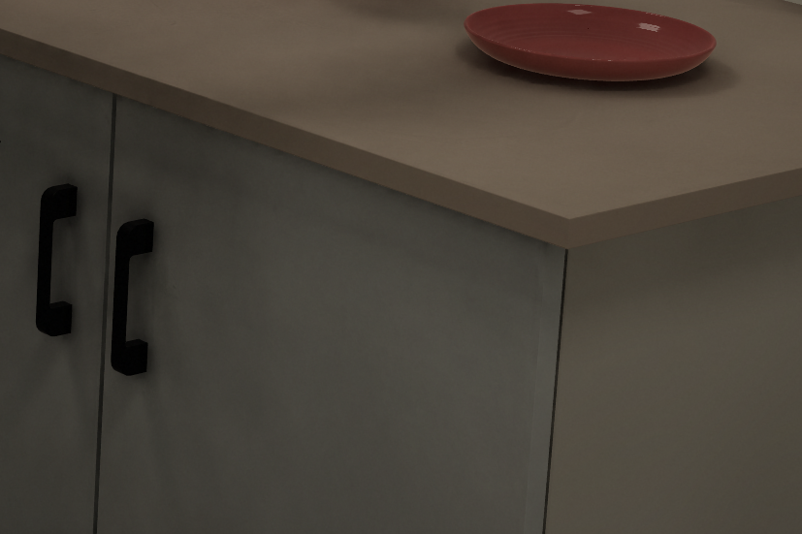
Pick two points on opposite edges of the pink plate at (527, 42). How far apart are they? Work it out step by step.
Real span: about 16.6 cm
Edges: (467, 33), (712, 51)
Span in the image = sqrt((712 - 467)^2 + (51 - 33)^2) = 246 px
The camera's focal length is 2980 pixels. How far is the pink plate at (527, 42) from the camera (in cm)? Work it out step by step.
Distance = focal length * real span / span in the image = 2980 * 16.6 / 246 = 201.1 cm
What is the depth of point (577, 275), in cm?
174.3
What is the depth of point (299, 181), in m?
1.867
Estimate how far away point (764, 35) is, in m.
2.187
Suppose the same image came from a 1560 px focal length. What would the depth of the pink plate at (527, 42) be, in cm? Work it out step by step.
Distance = focal length * real span / span in the image = 1560 * 16.6 / 246 = 105.3 cm
